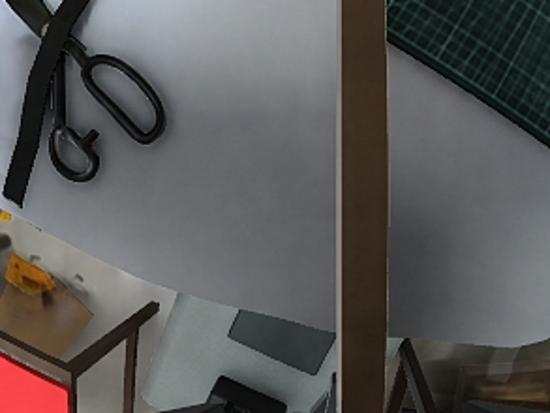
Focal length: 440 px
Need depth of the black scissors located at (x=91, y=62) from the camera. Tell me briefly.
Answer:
Looks like 316 mm.
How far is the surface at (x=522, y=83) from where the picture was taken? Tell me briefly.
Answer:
Approximately 275 mm.
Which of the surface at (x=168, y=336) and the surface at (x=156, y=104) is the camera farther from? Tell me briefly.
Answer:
My answer is the surface at (x=168, y=336).
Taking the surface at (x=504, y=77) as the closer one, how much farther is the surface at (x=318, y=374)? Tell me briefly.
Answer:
That's about 606 mm.
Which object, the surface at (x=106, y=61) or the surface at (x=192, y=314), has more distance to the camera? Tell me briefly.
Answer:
I think the surface at (x=192, y=314).
